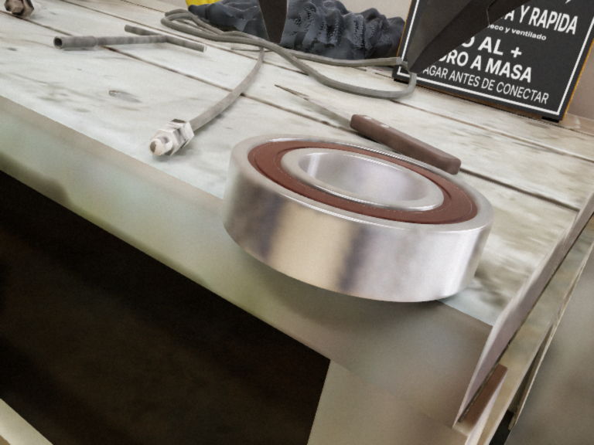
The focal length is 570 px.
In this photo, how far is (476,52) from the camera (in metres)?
0.712

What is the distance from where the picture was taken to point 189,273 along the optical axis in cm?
26.0

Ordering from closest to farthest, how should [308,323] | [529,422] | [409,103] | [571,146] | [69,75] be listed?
1. [308,323]
2. [69,75]
3. [571,146]
4. [409,103]
5. [529,422]

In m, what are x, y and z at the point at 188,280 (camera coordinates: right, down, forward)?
(-0.232, 0.123, 1.218)

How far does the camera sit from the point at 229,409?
2.890ft

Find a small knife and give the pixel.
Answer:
[405,146]

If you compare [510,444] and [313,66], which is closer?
[313,66]

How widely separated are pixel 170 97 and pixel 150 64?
0.124m

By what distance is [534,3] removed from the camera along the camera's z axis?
676mm

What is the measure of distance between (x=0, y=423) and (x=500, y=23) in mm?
668

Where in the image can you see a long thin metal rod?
(175,129)

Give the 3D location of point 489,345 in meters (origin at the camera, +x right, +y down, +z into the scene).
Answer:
(0.068, 0.043, 0.201)

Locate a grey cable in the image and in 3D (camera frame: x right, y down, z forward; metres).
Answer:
[198, 33], at (-0.131, -0.251, 0.756)

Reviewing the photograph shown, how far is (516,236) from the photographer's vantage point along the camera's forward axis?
0.271 metres

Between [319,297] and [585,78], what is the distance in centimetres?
79.8

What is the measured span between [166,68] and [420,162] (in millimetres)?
318

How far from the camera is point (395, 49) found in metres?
0.869

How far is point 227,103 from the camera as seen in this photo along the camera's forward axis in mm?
387

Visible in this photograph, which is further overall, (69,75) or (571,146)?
(571,146)

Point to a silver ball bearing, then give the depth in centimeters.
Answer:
[315, 193], 18.7 centimeters

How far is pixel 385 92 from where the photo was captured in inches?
22.94
